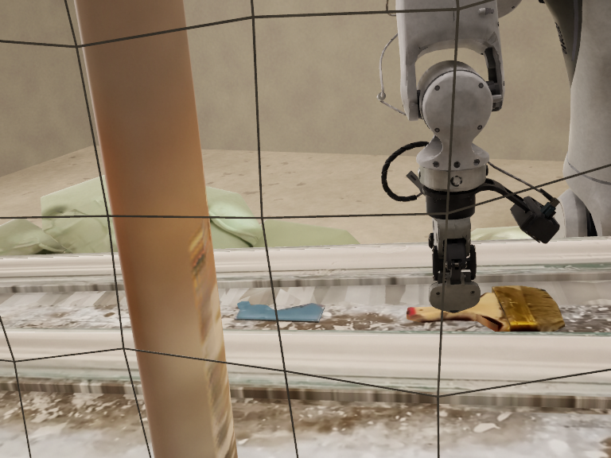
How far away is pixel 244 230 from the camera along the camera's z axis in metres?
2.409

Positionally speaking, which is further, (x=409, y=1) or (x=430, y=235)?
(x=430, y=235)

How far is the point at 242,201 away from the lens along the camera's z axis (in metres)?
2.581

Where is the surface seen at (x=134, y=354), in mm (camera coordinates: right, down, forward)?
(-202, 148, 743)

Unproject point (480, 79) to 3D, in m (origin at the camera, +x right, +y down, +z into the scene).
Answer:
(0.179, -0.153, 0.646)

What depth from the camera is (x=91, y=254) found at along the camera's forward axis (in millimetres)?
1086

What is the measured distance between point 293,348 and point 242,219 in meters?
1.767

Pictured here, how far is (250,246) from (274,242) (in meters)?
0.115

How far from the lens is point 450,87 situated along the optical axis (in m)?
0.645

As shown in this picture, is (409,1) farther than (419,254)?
No

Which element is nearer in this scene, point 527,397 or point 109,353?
point 527,397

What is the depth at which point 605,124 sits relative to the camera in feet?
3.085

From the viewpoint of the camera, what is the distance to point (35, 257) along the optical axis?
110.1cm

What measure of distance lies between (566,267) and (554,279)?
0.088ft

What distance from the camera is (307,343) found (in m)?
0.717

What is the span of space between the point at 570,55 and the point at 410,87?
0.398 m

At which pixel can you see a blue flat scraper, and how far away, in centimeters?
[284,315], 84.1 centimeters

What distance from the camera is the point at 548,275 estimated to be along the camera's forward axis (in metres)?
0.859
